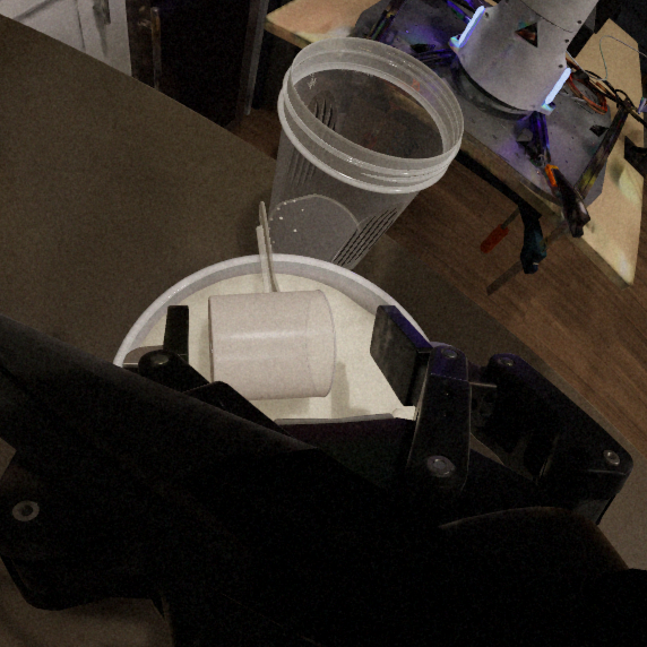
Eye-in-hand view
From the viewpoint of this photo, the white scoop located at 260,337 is 0.166 m away.
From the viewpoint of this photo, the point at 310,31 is 0.576 m away.
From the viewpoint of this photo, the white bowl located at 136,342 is 0.189 m away.
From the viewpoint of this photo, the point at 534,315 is 1.571 m away.
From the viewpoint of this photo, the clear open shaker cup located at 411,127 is 0.242 m away.
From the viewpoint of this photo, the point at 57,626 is 0.181 m away.
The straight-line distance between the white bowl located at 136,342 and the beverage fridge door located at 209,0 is 1.038 m.
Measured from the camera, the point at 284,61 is 1.319 m away.
